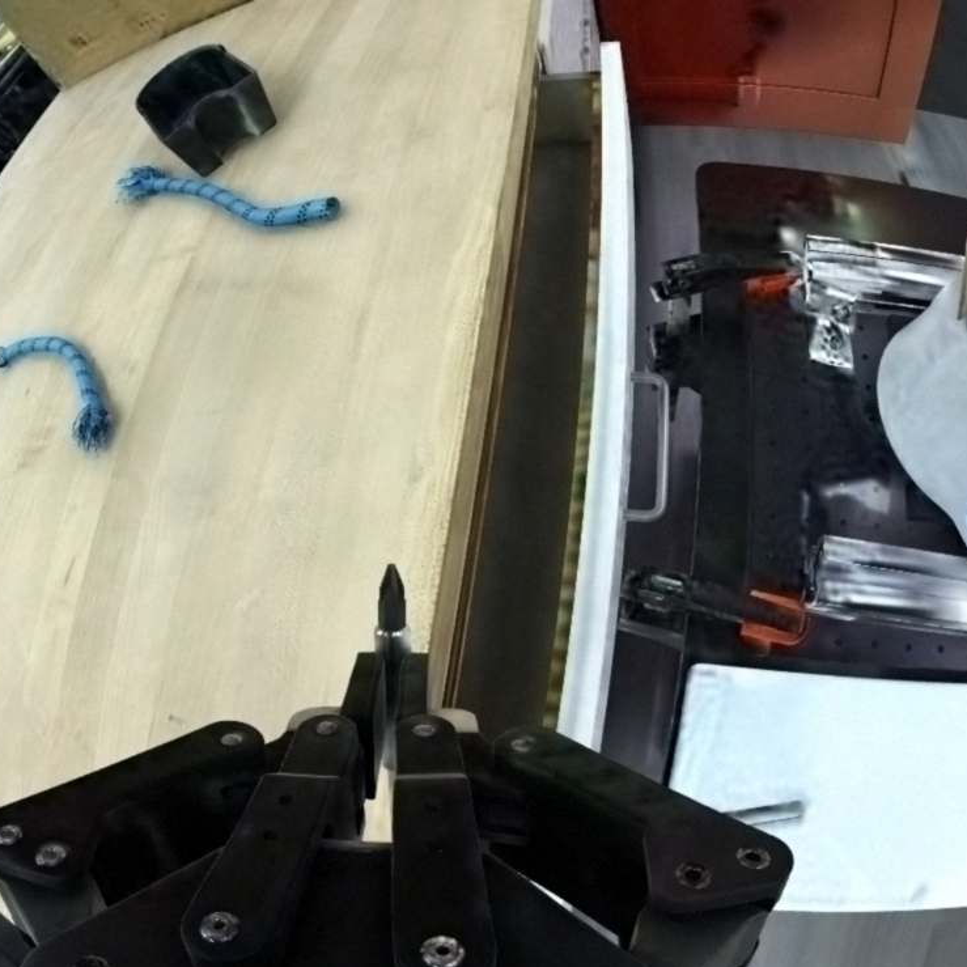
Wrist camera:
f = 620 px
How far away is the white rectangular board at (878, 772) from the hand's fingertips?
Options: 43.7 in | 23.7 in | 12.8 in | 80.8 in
12.8 in
